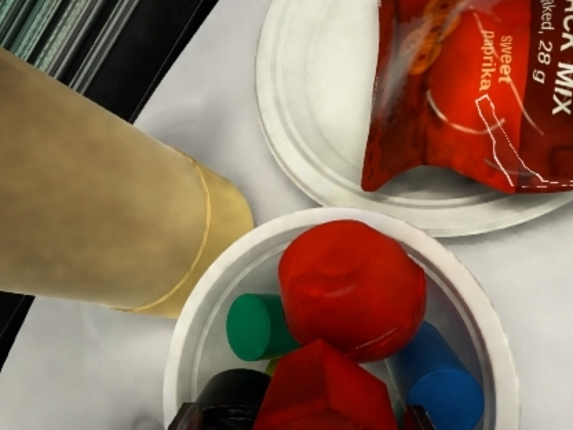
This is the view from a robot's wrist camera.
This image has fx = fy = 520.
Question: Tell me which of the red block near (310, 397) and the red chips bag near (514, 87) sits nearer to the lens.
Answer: It looks like the red block is nearer.

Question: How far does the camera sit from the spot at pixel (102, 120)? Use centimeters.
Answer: About 21.9 cm from the camera.

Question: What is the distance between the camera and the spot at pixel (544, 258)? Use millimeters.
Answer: 236 mm.

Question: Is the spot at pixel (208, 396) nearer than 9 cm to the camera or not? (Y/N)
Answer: N.

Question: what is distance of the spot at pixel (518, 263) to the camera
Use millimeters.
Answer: Depth: 240 mm.

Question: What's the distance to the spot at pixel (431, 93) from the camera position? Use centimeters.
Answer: About 22.7 cm from the camera.

